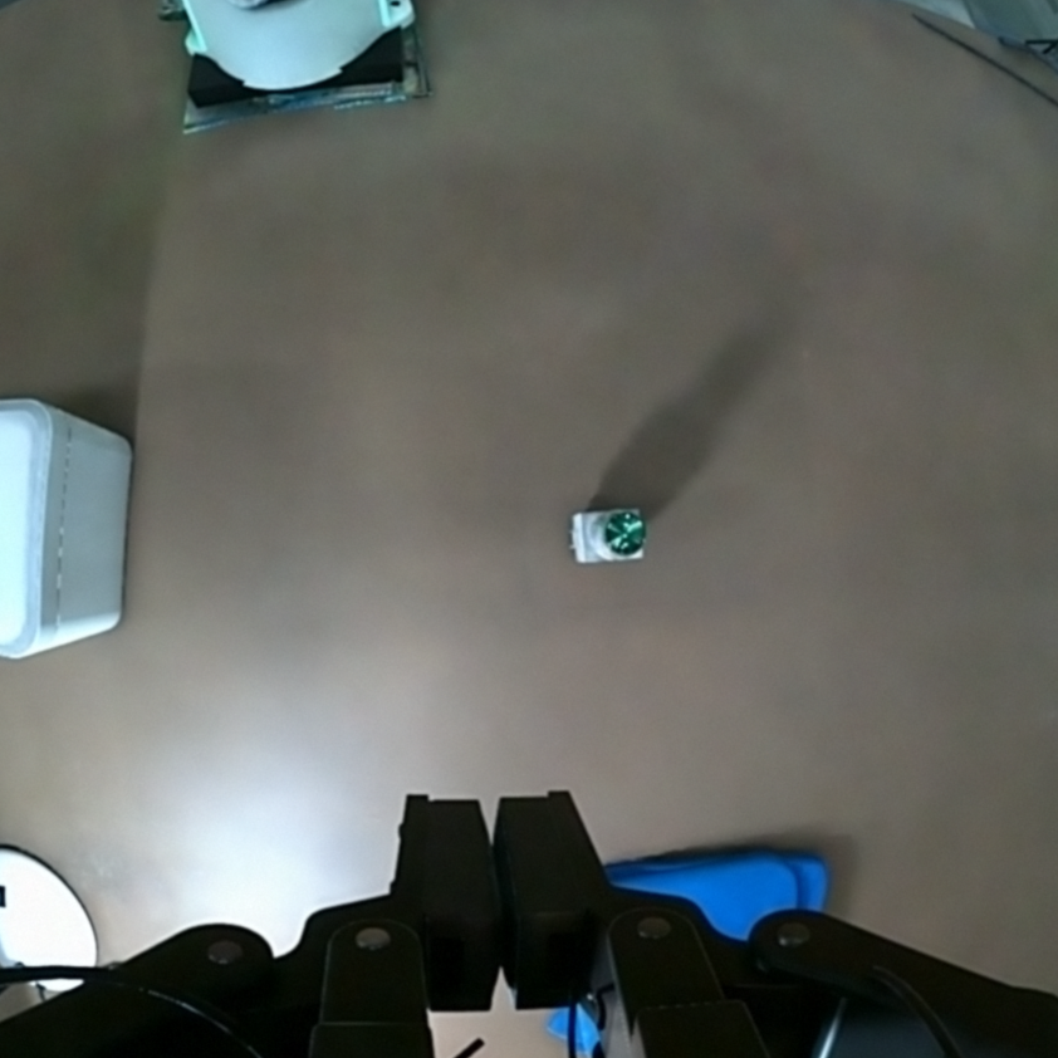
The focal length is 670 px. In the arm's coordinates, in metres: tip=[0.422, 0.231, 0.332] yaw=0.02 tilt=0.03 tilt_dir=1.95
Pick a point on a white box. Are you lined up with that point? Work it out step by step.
White box: pixel (29, 573)
Going straight down, the gripper lands at: (466, 643)
Error right in the image: about -0.245 m
Error up in the image: about 0.051 m
Image right, in the arm's axes = (cos(yaw), sin(yaw)) = (cos(0.02), sin(0.02)) = (1.000, 0.020)
Image up, in the arm's axes = (-sin(yaw), cos(yaw)) = (-0.020, 1.000)
Move = error right * image right + error up * image up = -0.245 * (1.000, 0.020) + 0.051 * (-0.020, 1.000) = (-0.246, 0.046) m
Target = tip + move = (0.422, 0.231) + (-0.246, 0.046) = (0.176, 0.277) m
Distance to move = sqrt((-0.246)^2 + 0.046^2) = 0.250 m
Lined up (within 0.02 m)? 0.250 >= 0.02, so no
